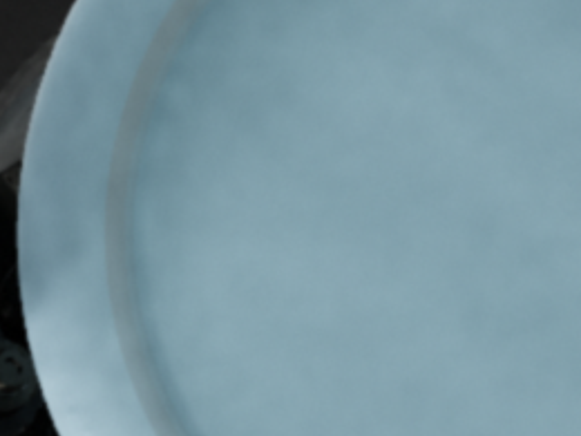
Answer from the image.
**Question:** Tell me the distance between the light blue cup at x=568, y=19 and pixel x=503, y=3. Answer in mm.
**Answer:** 4 mm

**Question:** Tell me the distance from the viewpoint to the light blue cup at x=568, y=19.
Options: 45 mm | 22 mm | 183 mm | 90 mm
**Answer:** 90 mm

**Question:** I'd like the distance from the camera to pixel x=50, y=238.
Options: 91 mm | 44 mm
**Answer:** 91 mm

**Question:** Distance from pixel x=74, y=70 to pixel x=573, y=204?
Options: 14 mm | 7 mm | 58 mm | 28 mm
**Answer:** 28 mm

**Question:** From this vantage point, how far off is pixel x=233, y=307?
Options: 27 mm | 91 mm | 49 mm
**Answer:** 91 mm

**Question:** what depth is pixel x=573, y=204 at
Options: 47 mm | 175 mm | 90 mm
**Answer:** 90 mm

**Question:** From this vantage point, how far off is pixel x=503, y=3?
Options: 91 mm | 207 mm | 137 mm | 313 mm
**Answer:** 91 mm

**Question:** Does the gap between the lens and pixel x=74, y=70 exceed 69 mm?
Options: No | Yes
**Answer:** Yes

